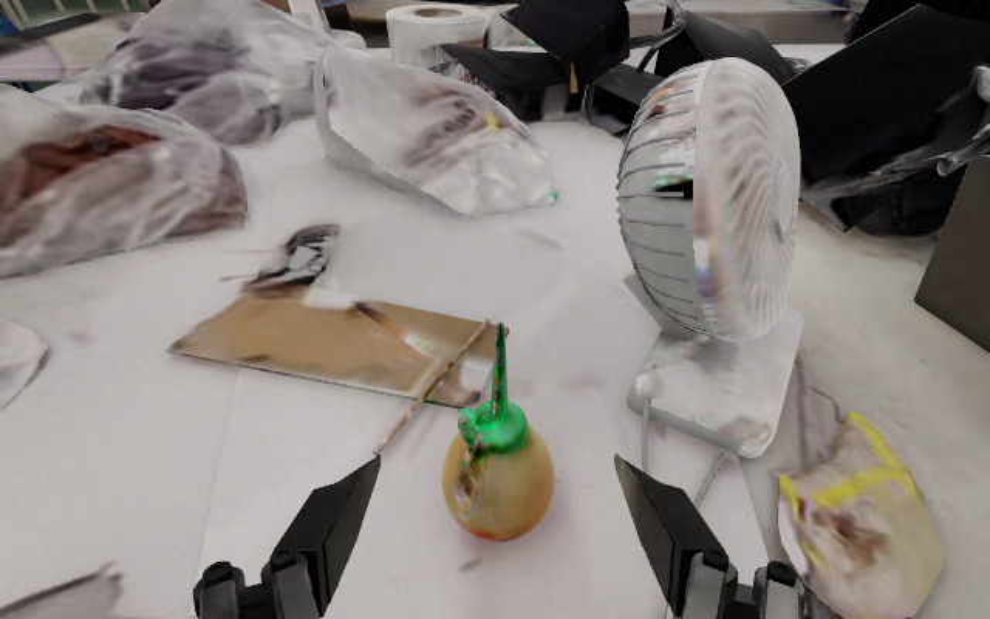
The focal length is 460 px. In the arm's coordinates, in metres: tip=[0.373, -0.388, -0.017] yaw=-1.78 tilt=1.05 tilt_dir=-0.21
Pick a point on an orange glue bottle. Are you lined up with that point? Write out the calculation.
Orange glue bottle: at (475, 491)
Spot straight below the gripper: (496, 527)
Error right in the picture ≈ -0.010 m
Error up in the picture ≈ 0.009 m
Picture right, in the arm's axes = (cos(yaw), sin(yaw)) = (cos(-1.78), sin(-1.78)) = (-0.208, -0.978)
Picture up, in the arm's axes = (-sin(yaw), cos(yaw)) = (0.978, -0.208)
Move = error right * picture right + error up * picture up = -0.010 * (-0.208, -0.978) + 0.009 * (0.978, -0.208) = (0.011, 0.008) m
New position = tip + move = (0.373, -0.388) + (0.011, 0.008) = (0.384, -0.380) m
Length of the move = sqrt(0.011^2 + 0.008^2) = 0.014 m
Lined up (within 0.02 m)? 0.014 < 0.02, so yes
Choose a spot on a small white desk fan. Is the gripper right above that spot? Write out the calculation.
Small white desk fan: at (732, 231)
Spot straight below the gripper: (496, 527)
Error right in the picture ≈ 0.108 m
Error up in the picture ≈ 0.086 m
Picture right, in the arm's axes = (cos(yaw), sin(yaw)) = (cos(-1.78), sin(-1.78)) = (-0.208, -0.978)
Picture up, in the arm's axes = (-sin(yaw), cos(yaw)) = (0.978, -0.208)
Move = error right * picture right + error up * picture up = 0.108 * (-0.208, -0.978) + 0.086 * (0.978, -0.208) = (0.062, -0.124) m
New position = tip + move = (0.373, -0.388) + (0.062, -0.124) = (0.435, -0.512) m
Length of the move = sqrt(0.062^2 + (-0.124)^2) = 0.139 m
Lined up (within 0.02 m)? 0.139 >= 0.02, so no
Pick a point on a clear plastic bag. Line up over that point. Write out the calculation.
Clear plastic bag: at (441, 157)
Spot straight below the gripper: (496, 527)
Error right in the picture ≈ -0.060 m
Error up in the picture ≈ 0.400 m
Picture right, in the arm's axes = (cos(yaw), sin(yaw)) = (cos(-1.78), sin(-1.78)) = (-0.208, -0.978)
Picture up, in the arm's axes = (-sin(yaw), cos(yaw)) = (0.978, -0.208)
Move = error right * picture right + error up * picture up = -0.060 * (-0.208, -0.978) + 0.400 * (0.978, -0.208) = (0.404, -0.025) m
New position = tip + move = (0.373, -0.388) + (0.404, -0.025) = (0.777, -0.413) m
Length of the move = sqrt(0.404^2 + (-0.025)^2) = 0.405 m
Lined up already (within 0.02 m)? 0.405 >= 0.02, so no
